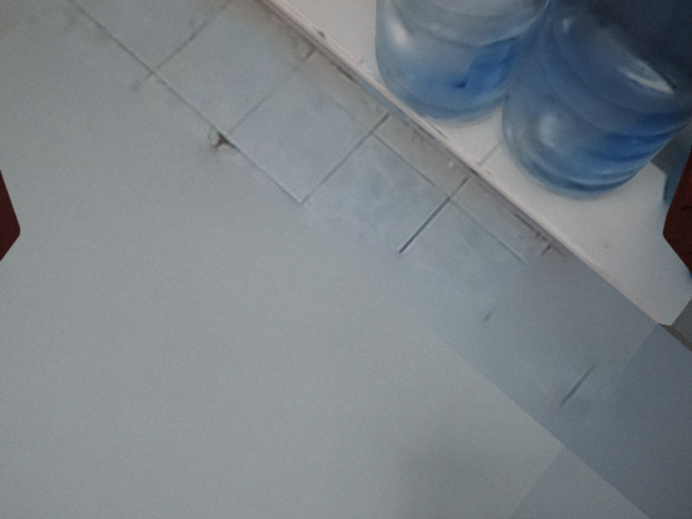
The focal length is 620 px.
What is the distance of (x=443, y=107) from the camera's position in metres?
1.08

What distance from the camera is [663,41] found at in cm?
76.1

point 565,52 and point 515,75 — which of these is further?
point 515,75

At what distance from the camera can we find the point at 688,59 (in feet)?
2.51

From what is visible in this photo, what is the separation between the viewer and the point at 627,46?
77.2 cm

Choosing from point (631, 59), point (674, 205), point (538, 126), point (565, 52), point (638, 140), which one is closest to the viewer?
point (674, 205)

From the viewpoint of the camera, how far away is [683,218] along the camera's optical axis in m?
0.08

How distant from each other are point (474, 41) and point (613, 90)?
20.8 cm

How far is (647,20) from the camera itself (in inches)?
29.87

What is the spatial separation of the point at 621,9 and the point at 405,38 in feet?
1.03

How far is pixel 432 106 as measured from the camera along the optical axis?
1.08 metres

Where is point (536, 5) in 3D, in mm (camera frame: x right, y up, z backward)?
(267, 355, -871)

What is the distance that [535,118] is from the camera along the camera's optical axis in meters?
0.98

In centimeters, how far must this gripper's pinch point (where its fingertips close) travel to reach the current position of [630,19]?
82.3

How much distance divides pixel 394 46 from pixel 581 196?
1.372ft

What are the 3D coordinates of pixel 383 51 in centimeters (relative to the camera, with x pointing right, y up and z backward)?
(6.4, 35.3, -105.8)

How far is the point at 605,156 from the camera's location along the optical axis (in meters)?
0.95

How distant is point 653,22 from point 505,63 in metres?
0.25

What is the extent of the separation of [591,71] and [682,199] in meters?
0.82

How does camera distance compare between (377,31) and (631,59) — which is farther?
(377,31)

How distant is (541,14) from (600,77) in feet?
0.61

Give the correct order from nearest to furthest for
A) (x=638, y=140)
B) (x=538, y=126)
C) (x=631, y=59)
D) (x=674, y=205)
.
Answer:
1. (x=674, y=205)
2. (x=631, y=59)
3. (x=638, y=140)
4. (x=538, y=126)

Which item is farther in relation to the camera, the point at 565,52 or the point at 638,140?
the point at 638,140

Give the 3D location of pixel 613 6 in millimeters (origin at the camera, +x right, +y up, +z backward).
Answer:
(332, 314, -773)

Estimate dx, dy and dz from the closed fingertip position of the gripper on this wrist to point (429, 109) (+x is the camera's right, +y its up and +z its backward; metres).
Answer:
(0.146, 0.250, -1.009)

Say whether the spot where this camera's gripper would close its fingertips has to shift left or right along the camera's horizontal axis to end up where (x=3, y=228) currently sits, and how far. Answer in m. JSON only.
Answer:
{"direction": "left", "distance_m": 0.042}
